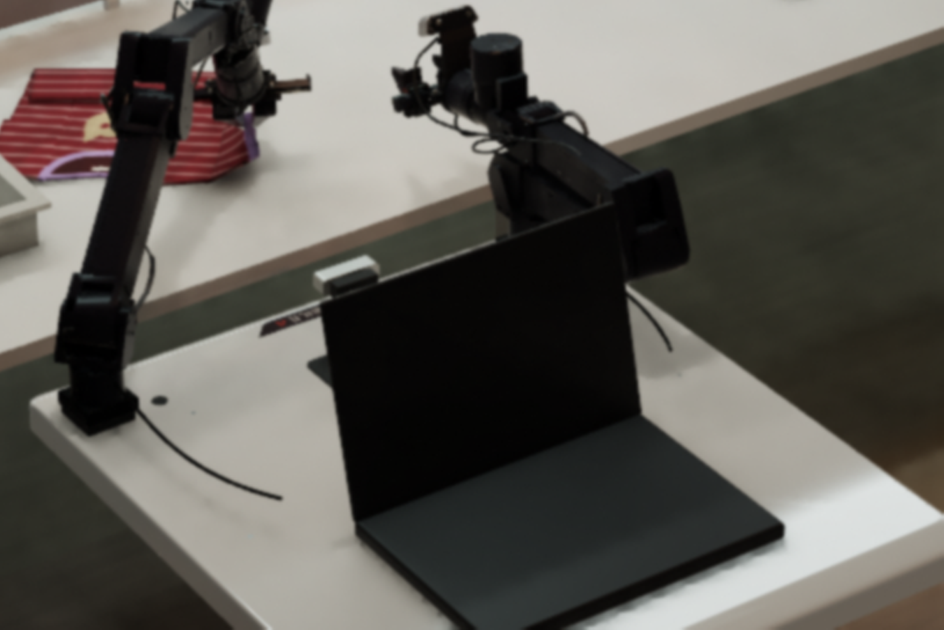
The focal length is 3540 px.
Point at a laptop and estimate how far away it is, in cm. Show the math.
Location: (535, 458)
Edge pixels: (456, 255), (604, 612)
Size in pixels = √((604 − 456)² + (612 − 255)²) = 386 px
Real size ≈ 41.3 cm
Distance from the camera = focal length × real size ÷ size in pixels = 3540 × 41.3 ÷ 386 = 378.8 cm
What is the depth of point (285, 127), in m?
4.57
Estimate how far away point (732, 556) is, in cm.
371.4
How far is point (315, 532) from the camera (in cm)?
377.1
